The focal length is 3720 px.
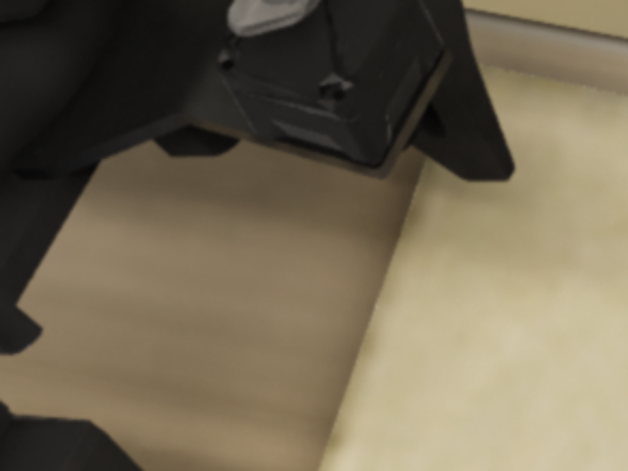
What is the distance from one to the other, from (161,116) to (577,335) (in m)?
0.210

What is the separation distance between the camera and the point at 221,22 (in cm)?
61.8

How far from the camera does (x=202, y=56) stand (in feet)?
2.019

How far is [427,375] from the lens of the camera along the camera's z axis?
2.623 feet

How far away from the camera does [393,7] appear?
580 millimetres

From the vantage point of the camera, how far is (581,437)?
79.2cm

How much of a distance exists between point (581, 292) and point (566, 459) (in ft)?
0.127

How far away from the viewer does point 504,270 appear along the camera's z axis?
80.8 centimetres

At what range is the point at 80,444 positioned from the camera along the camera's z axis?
0.632 m

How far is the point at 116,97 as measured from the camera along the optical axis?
62.7cm

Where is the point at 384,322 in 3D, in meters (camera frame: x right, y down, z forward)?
(0.015, 0.019, 0.806)

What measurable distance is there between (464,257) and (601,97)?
0.049 m

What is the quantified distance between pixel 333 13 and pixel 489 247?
0.233m

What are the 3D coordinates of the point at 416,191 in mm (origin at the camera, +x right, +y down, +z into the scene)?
(23, -10, 819)

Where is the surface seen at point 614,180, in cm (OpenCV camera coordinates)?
(6.6, -1.2, 81.6)

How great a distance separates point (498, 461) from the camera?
790mm
